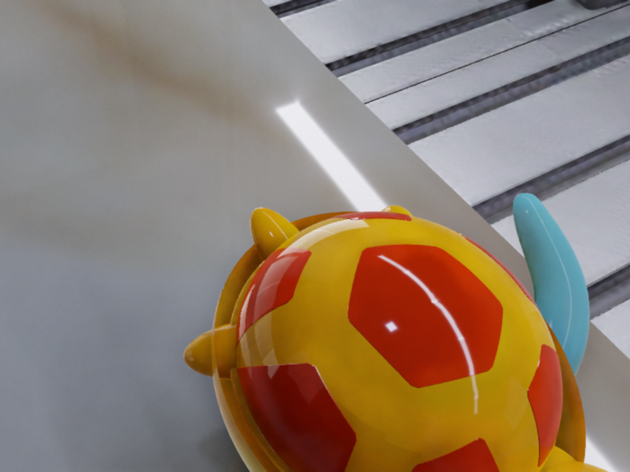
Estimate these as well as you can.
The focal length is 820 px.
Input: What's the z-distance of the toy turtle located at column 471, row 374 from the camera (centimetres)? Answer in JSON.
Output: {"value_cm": 14}
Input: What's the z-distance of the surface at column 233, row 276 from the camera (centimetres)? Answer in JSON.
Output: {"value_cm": 17}
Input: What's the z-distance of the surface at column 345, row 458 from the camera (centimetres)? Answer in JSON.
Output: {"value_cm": 14}
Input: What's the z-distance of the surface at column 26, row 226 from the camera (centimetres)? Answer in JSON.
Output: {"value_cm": 23}
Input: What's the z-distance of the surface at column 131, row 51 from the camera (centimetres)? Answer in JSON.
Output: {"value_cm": 28}
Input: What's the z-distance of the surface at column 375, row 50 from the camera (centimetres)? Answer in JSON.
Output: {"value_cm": 30}
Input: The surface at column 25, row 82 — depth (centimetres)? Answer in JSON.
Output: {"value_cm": 27}
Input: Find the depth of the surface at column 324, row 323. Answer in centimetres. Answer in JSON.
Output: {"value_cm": 14}
